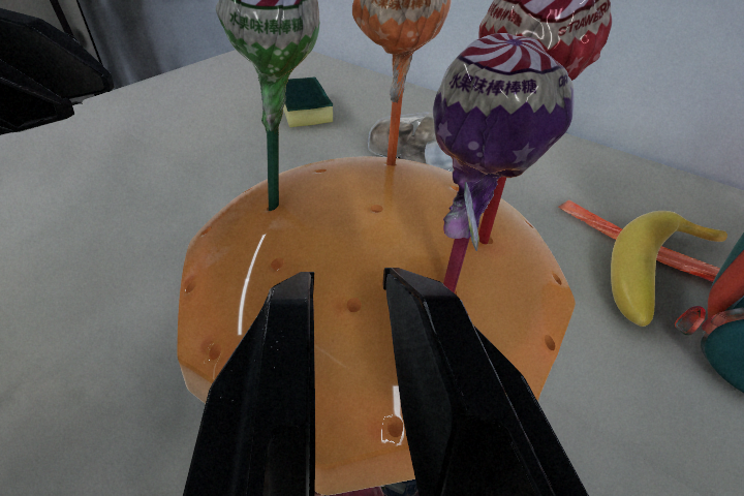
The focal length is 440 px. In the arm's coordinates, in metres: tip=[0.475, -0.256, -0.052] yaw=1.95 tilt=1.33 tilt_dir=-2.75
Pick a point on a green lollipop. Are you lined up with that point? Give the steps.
Green lollipop: at (286, 45)
Where the gripper would land if lowered vertically: (350, 341)
Gap right in the picture ≈ -0.013 m
Gap up in the picture ≈ 0.047 m
Picture right, in the arm's axes = (cos(yaw), sin(yaw)) = (cos(1.95), sin(1.95)) = (-0.370, 0.929)
Picture up, in the arm's axes = (-sin(yaw), cos(yaw)) = (-0.929, -0.370)
Move = gap right · picture right + gap up · picture up = -0.013 · (-0.370, 0.929) + 0.047 · (-0.929, -0.370) = (-0.039, -0.029) m
New position = tip + move = (0.475, -0.256) + (-0.039, -0.029) = (0.436, -0.285) m
Distance to move = √((-0.039)² + (-0.029)²) = 0.049 m
Lined up (within 0.02 m)? 0.049 ≥ 0.02, so no
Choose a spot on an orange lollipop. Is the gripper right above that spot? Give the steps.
Orange lollipop: at (397, 20)
Where the gripper would land if lowered vertically: (350, 341)
Gap right in the picture ≈ 0.017 m
Gap up in the picture ≈ 0.061 m
Picture right, in the arm's axes = (cos(yaw), sin(yaw)) = (cos(1.95), sin(1.95)) = (-0.370, 0.929)
Picture up, in the arm's axes = (-sin(yaw), cos(yaw)) = (-0.929, -0.370)
Move = gap right · picture right + gap up · picture up = 0.017 · (-0.370, 0.929) + 0.061 · (-0.929, -0.370) = (-0.063, -0.007) m
New position = tip + move = (0.475, -0.256) + (-0.063, -0.007) = (0.412, -0.263) m
Distance to move = √((-0.063)² + (-0.007)²) = 0.063 m
Lined up (within 0.02 m)? 0.063 ≥ 0.02, so no
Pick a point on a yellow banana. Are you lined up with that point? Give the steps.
Yellow banana: at (632, 274)
Where the gripper would land if lowered vertically: (350, 341)
Gap right in the picture ≈ 0.264 m
Gap up in the picture ≈ 0.182 m
Picture right, in the arm's axes = (cos(yaw), sin(yaw)) = (cos(1.95), sin(1.95)) = (-0.370, 0.929)
Picture up, in the arm's axes = (-sin(yaw), cos(yaw)) = (-0.929, -0.370)
Move = gap right · picture right + gap up · picture up = 0.264 · (-0.370, 0.929) + 0.182 · (-0.929, -0.370) = (-0.267, 0.178) m
New position = tip + move = (0.475, -0.256) + (-0.267, 0.178) = (0.208, -0.078) m
Distance to move = √((-0.267)² + 0.178²) = 0.321 m
Lined up (within 0.02 m)? 0.321 ≥ 0.02, so no
